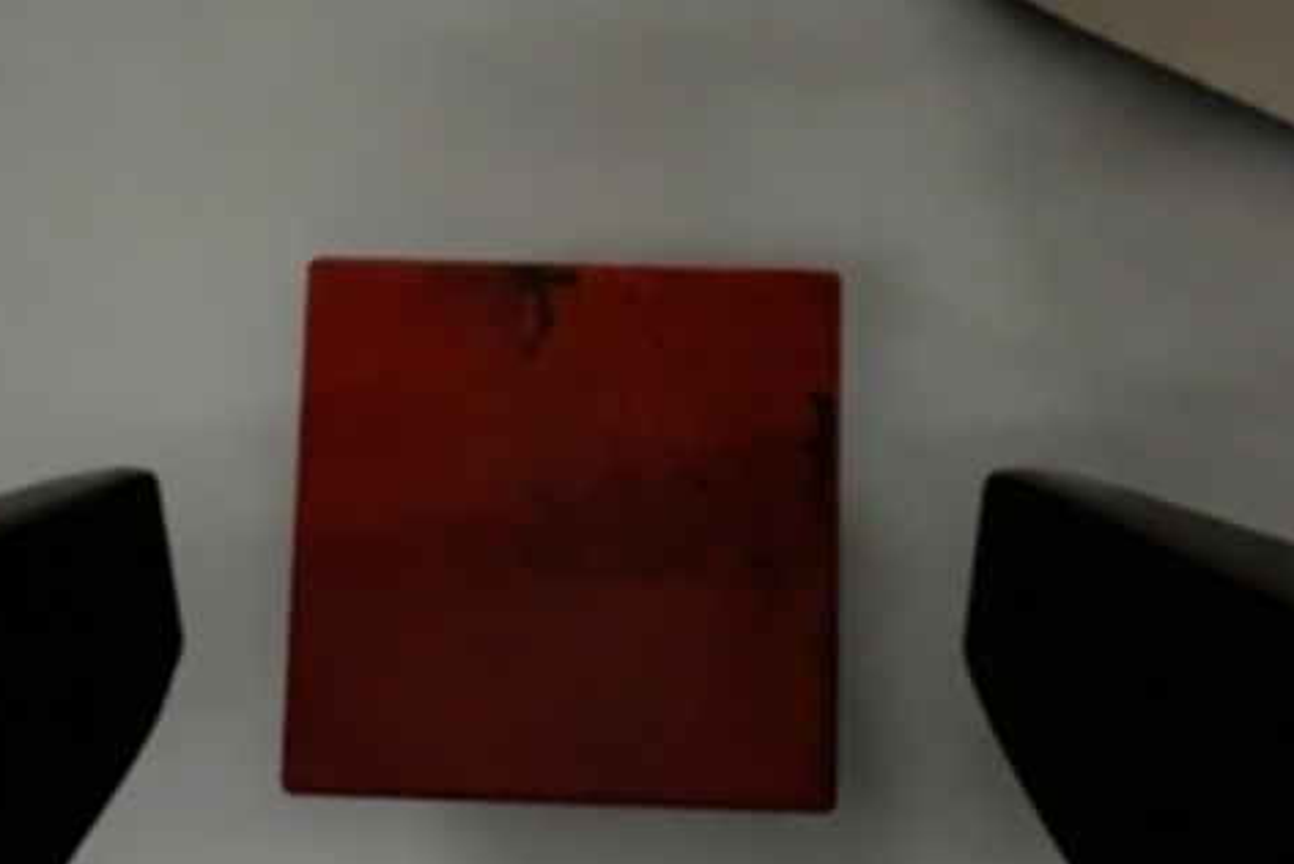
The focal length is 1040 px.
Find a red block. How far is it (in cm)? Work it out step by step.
Pixel: (516, 423)
Opposite edges: (293, 527), (838, 542)
Apparent span = sqrt((838 - 293)^2 + (542 - 527)^2) = 545 px
True span: about 4.9 cm
Distance from the camera = focal length * true span / apparent span = 1040 * 4.9 / 545 = 9.4 cm
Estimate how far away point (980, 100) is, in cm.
14.6
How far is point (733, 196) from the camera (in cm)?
14.5
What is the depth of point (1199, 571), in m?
0.067
